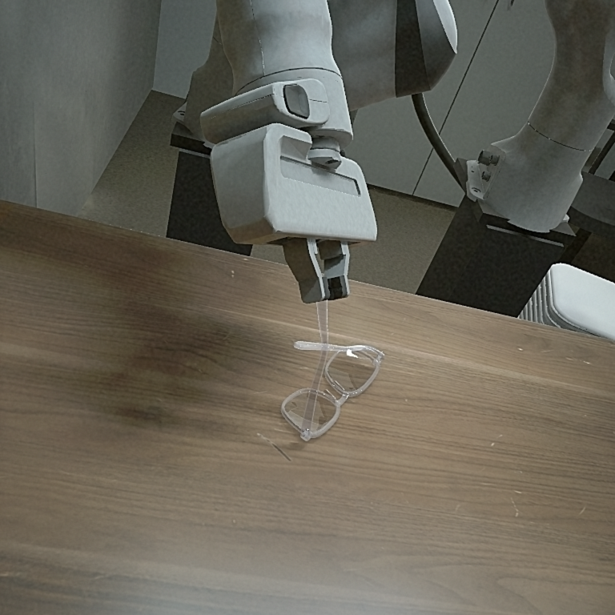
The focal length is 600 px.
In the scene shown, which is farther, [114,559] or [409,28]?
[409,28]

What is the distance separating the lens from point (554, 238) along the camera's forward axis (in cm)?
99.2

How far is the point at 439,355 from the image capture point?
2.216ft

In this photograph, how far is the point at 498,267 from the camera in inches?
40.02

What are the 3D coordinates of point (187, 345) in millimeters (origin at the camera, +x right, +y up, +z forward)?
(-116, -37, 578)

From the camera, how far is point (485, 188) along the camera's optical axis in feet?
3.313

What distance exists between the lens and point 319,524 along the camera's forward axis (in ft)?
1.542

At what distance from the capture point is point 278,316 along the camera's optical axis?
649 mm

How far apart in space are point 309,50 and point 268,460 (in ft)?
1.071

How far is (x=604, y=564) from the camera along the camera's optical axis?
51.7 cm

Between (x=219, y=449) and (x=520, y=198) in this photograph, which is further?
(x=520, y=198)

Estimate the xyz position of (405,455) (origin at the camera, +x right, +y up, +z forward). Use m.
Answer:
(0.090, -0.136, 0.549)

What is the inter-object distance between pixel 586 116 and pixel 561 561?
2.100ft

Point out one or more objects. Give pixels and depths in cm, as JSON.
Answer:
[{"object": "clear glasses", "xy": [306, 411], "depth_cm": 49.9}]

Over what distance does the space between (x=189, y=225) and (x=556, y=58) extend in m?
0.604

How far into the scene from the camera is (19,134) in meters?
1.420

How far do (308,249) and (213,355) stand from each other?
0.193 meters

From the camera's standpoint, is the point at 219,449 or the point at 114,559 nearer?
the point at 114,559
